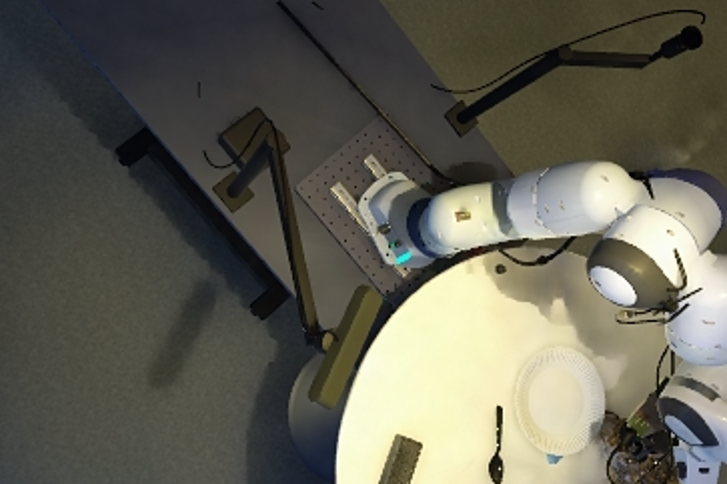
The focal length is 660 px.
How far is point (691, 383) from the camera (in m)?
1.11
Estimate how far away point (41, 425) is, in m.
2.10
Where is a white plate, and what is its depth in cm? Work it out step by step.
Pixel: (567, 411)
Endpoints: (559, 346), (559, 455)
Apparent span = 455 - 346 = 109 px
Physical span ≈ 22.5 cm
Depth = focal length * physical span / apparent span = 660 * 22.5 / 109 = 136.2 cm
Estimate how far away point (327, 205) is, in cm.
149.1
